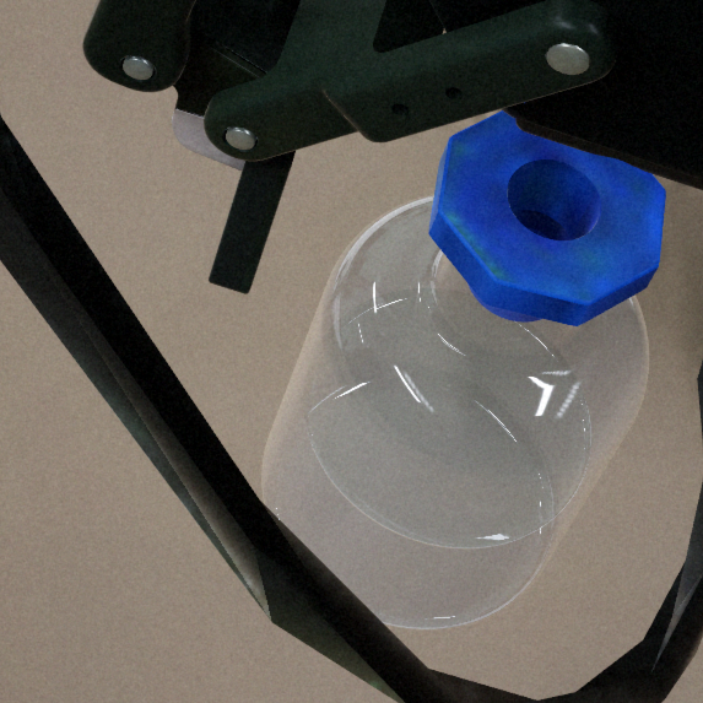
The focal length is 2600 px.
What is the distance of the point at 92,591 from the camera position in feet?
1.48

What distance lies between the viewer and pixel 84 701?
44.1cm

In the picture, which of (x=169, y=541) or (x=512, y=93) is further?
(x=169, y=541)

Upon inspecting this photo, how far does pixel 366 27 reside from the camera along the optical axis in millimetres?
357

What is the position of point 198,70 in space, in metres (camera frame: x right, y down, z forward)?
(-0.022, -0.040, 0.370)

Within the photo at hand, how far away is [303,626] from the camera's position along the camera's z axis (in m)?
0.17

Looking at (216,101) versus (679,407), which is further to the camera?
(679,407)

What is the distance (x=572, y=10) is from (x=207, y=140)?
0.07 meters

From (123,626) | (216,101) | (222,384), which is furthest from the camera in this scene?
(222,384)

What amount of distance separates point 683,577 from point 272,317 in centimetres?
22.3

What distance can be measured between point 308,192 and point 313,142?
0.14m

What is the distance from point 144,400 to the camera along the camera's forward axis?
6.04 inches

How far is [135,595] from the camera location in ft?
1.49

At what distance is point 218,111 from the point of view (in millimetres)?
368

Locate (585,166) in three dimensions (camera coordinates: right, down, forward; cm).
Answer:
(3.6, -2.8, 39.7)

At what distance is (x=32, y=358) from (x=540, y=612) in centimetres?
10.3

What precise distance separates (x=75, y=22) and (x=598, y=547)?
0.15 metres

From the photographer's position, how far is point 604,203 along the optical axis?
394 millimetres

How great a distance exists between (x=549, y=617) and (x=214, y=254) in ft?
0.31

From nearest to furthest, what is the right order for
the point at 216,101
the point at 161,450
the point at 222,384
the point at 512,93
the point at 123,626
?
the point at 161,450, the point at 512,93, the point at 216,101, the point at 123,626, the point at 222,384

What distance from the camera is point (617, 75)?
0.34 meters

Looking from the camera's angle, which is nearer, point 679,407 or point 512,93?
point 512,93

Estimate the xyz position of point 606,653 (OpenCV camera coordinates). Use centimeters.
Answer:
(4.6, 5.4, 46.7)
